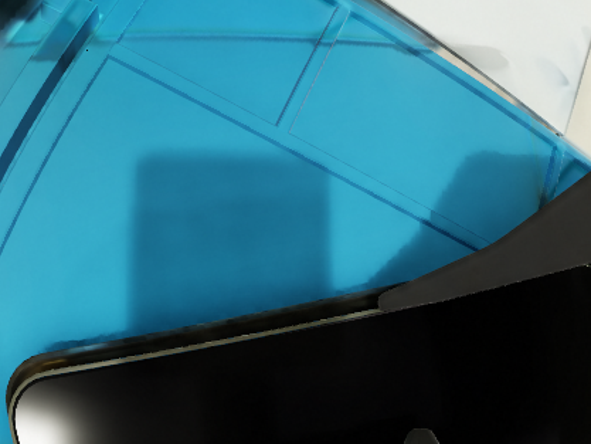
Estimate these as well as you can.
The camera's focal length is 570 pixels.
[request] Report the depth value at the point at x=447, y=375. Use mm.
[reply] Roughly 126 millimetres
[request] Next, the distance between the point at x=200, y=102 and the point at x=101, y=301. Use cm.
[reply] Roughly 5.3 centimetres
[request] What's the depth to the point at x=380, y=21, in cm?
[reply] Roughly 15.6 centimetres
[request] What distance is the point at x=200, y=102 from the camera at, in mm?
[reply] Roughly 137 millimetres
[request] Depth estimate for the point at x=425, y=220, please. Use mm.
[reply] Roughly 149 millimetres
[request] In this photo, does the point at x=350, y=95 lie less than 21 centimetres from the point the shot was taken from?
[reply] Yes
